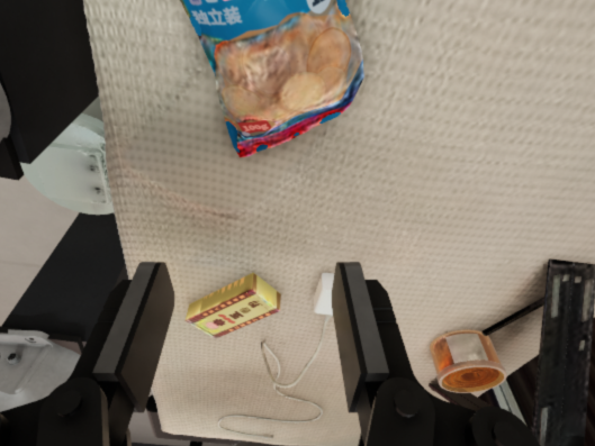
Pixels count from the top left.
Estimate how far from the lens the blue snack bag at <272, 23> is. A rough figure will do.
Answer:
22 cm
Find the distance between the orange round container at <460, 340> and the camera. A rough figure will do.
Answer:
52 cm
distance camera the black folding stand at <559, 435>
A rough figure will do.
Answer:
42 cm
